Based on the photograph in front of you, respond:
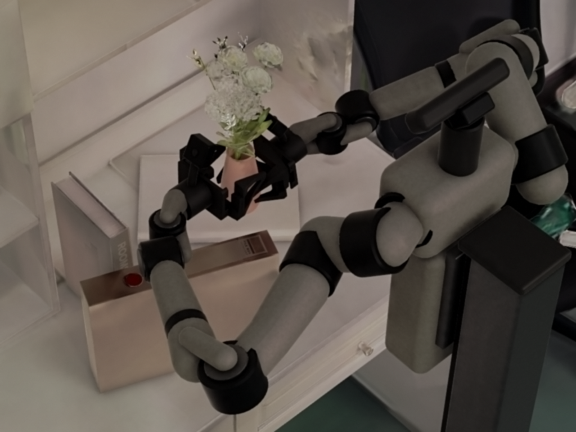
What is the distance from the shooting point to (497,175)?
235.9 cm

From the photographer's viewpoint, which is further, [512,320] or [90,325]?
[90,325]

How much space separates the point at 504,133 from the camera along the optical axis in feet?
7.89

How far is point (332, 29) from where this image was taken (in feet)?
9.89

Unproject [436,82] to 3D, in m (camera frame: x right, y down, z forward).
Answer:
(0.246, -0.222, 2.680)

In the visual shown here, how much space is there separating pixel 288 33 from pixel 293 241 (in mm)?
872

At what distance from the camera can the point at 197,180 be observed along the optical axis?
2540mm

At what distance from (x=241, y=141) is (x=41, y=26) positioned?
375 millimetres

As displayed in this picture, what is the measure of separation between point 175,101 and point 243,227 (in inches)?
12.62

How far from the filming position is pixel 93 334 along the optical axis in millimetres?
2605

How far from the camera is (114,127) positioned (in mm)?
3044

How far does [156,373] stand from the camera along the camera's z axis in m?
2.74

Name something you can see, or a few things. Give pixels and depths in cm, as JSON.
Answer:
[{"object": "grey book", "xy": [82, 226], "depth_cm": 267.1}]

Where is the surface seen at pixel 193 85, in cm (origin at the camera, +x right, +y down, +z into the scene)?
(-18.3, -25.3, 313.4)

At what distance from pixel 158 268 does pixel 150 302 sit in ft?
0.67

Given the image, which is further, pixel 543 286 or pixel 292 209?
pixel 292 209

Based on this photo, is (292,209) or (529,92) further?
(292,209)

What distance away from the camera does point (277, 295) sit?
2291 mm
